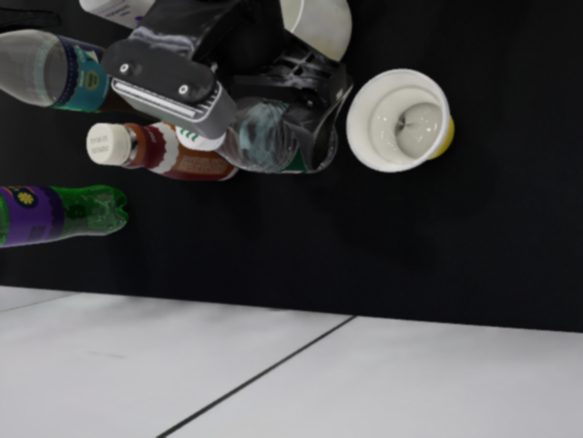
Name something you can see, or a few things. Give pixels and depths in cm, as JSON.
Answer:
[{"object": "green soda bottle", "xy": [81, 213], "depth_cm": 54.7}]

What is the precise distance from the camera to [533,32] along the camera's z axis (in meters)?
0.38

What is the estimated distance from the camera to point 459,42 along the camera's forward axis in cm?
40.7

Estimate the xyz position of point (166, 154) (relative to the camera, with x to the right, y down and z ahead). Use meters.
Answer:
(-0.110, -0.057, 0.430)

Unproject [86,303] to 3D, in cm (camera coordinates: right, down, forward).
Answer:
(-25.4, 10.4, 60.5)

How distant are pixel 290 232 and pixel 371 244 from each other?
0.288 ft

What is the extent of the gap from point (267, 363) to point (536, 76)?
301 millimetres

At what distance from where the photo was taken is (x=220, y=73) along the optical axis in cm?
30.2

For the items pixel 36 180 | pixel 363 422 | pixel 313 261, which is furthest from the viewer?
pixel 36 180

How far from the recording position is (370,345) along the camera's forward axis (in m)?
0.38

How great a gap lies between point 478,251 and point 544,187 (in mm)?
72

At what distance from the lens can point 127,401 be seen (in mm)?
298

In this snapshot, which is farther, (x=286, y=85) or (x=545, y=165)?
(x=545, y=165)

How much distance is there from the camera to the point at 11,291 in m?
0.71

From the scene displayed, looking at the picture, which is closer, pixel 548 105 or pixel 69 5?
pixel 548 105

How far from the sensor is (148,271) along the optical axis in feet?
1.98

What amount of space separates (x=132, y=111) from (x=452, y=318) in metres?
0.37

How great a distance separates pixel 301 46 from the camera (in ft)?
1.05
